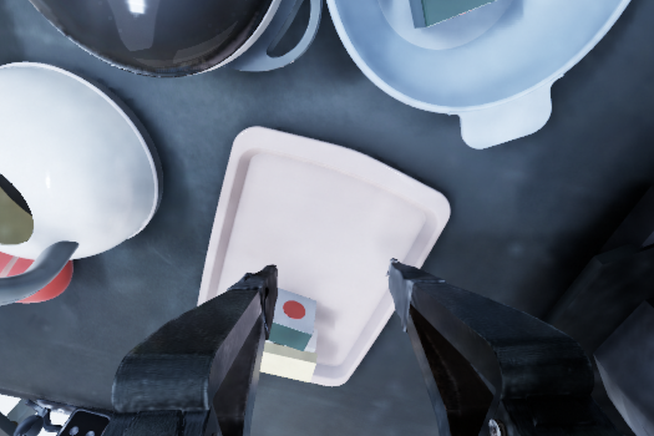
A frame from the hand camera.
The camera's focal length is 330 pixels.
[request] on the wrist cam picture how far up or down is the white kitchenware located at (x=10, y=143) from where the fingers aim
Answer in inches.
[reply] up by 1.7
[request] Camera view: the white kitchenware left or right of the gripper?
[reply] left
